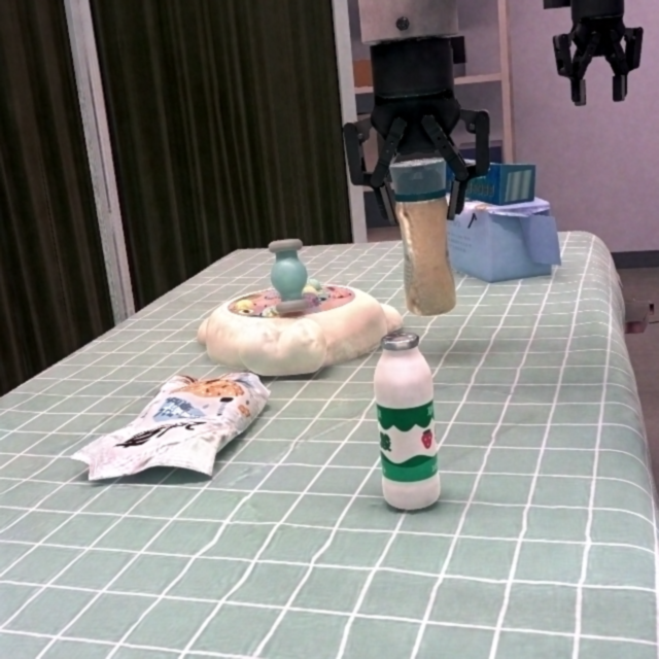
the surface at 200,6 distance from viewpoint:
64 inches
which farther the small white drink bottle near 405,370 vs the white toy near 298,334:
the white toy
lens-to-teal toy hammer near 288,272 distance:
37 inches
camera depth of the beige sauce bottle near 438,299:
35 inches
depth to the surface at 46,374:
39 inches
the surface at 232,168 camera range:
67 inches
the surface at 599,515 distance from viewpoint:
23 inches
